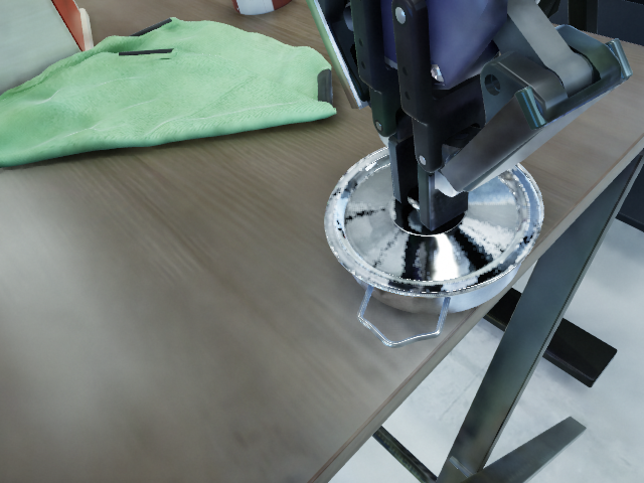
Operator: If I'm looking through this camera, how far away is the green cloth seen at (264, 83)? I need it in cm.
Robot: 38.2
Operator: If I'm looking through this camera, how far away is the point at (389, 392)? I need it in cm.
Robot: 21.4
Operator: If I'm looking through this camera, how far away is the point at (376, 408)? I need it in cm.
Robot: 21.1
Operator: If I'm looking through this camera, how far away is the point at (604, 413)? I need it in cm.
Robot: 85.6
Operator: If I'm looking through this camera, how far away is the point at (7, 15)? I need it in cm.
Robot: 40.2
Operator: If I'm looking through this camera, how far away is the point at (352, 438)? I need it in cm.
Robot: 20.5
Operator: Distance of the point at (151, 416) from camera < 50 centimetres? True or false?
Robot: True
